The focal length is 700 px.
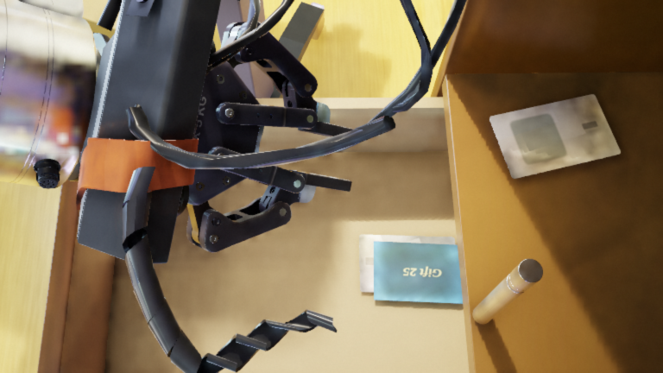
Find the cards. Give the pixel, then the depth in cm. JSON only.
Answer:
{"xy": [425, 277], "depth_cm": 61.4}

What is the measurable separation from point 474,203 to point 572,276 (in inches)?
3.40

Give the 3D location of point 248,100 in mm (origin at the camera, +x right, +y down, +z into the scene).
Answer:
(-48, -49, 404)

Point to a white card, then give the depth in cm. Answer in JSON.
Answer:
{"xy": [587, 125], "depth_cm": 54.1}

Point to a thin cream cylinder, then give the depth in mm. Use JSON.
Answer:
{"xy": [500, 301], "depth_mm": 424}

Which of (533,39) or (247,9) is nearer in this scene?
(533,39)

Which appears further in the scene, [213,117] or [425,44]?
[213,117]

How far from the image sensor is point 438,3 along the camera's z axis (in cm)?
191.6

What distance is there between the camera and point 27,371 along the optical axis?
1.537 meters

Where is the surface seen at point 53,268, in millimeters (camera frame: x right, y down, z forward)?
(-200, 59, 505)

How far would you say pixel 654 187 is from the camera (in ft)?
1.728

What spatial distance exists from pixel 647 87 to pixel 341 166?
10.55 inches

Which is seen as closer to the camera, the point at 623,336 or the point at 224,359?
the point at 224,359

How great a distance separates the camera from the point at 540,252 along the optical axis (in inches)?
19.94

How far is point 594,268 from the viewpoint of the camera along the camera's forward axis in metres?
0.503

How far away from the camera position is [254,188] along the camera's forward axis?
0.646 meters

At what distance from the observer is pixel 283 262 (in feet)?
2.036

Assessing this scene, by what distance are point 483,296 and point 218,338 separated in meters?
0.232

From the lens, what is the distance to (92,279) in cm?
55.5

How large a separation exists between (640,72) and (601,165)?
9.2 cm
